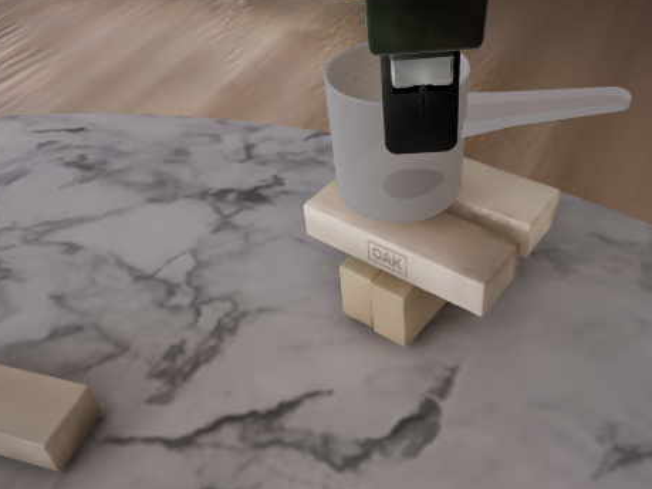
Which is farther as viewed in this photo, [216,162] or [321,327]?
[216,162]

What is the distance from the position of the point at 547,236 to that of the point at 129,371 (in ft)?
0.573

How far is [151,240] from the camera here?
321 millimetres

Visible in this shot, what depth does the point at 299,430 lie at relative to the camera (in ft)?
0.776

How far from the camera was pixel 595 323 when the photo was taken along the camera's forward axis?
25.7cm

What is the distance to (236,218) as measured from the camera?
327mm

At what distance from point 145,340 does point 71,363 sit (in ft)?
0.092

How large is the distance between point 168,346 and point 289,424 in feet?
0.202

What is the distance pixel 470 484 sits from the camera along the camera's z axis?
0.705ft

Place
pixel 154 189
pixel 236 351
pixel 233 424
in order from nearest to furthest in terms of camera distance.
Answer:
pixel 233 424, pixel 236 351, pixel 154 189

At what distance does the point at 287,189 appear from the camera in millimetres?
340

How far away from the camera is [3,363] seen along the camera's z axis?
10.80 inches

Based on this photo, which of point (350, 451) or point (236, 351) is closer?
point (350, 451)

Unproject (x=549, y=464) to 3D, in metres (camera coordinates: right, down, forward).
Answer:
(0.068, 0.067, 0.217)

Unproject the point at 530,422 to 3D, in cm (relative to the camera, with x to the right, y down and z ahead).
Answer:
(6.6, 5.8, 22.9)

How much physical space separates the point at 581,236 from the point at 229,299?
0.483 ft

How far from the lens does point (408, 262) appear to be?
240 mm
